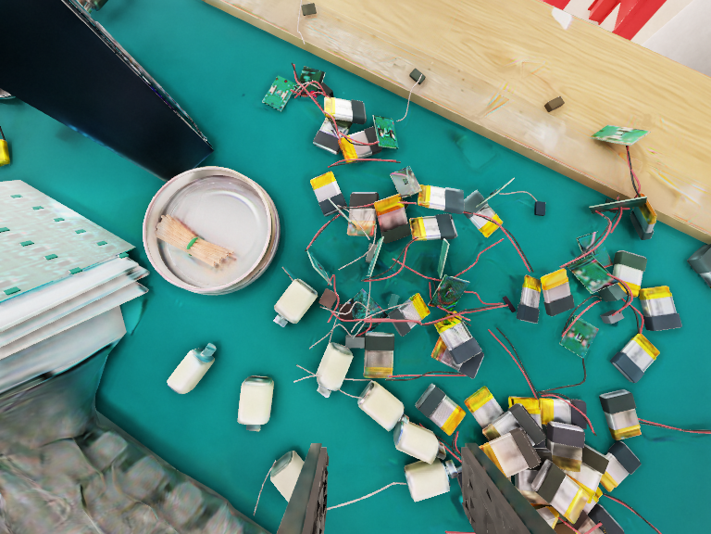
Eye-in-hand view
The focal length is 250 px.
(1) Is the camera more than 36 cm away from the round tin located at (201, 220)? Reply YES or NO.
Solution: NO
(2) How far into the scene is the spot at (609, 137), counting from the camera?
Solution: 18.0 cm
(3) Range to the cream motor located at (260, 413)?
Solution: 16.4 cm
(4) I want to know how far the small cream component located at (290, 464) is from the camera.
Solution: 15.8 cm
